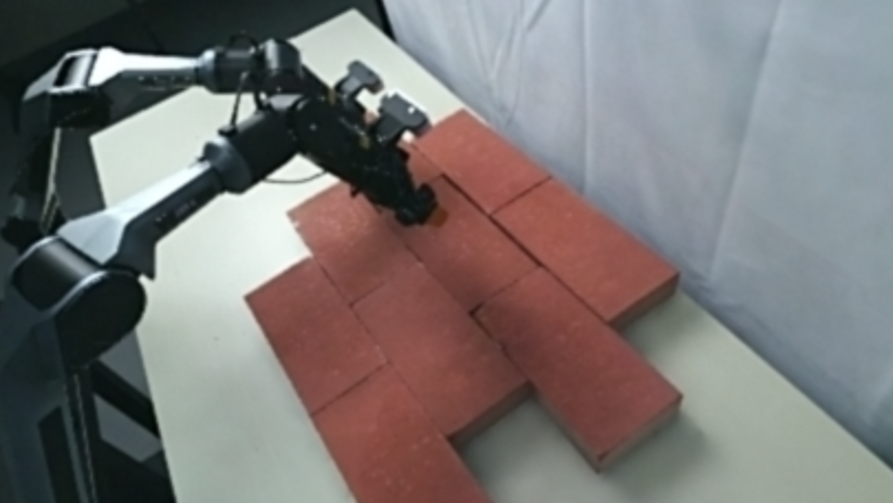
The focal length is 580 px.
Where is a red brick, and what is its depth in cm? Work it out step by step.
Pixel: (605, 396)
Edges: (510, 284), (643, 439)
Size in the image = sqrt((643 - 510)**2 + (439 - 284)**2) = 204 px
Real size ~ 24.0 cm
Distance = focal length * real size / size in the image = 580 * 24.0 / 204 = 68.2 cm
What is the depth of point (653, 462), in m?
0.637
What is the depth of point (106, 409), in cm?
177.2
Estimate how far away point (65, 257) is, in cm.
45.2
